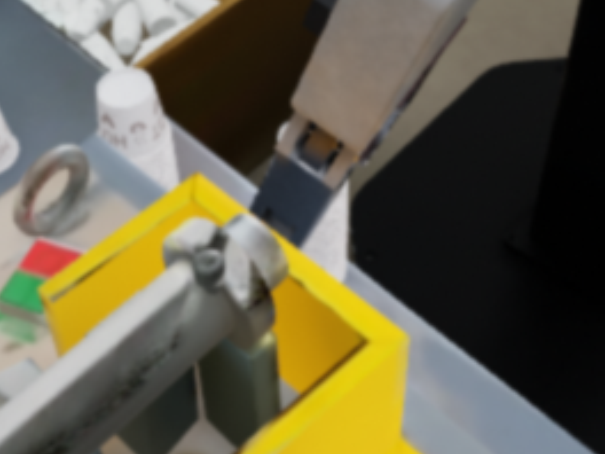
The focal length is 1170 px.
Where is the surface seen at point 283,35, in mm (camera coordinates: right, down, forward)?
(-27, -263, 1609)

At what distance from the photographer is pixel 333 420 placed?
0.43 m

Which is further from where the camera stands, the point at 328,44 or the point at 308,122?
the point at 308,122

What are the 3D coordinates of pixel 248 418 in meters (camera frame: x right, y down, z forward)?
(-0.021, 0.074, 0.449)

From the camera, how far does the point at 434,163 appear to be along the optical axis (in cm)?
139.3

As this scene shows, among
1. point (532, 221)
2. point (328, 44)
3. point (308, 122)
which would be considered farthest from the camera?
point (532, 221)

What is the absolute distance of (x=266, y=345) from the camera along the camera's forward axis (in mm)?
417

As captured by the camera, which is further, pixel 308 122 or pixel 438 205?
pixel 438 205

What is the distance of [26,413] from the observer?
36.6cm

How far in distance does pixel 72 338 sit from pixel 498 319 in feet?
2.76

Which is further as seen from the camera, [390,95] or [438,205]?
[438,205]

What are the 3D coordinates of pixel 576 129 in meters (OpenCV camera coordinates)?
(0.263, -0.094, 1.143)

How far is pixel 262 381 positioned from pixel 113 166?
0.21 m

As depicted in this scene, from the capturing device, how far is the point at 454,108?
144.7 centimetres

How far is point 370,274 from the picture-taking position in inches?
51.00

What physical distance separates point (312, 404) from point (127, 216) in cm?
19.6

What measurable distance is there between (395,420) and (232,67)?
1.13 m

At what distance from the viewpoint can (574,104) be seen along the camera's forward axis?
1123 mm

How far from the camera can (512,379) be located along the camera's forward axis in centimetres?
121.0

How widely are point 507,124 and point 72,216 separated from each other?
0.93m

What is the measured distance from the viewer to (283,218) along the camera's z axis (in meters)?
0.64

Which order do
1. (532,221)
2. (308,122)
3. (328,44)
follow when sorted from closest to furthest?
(328,44), (308,122), (532,221)

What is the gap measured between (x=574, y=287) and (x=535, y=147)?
20.7 centimetres
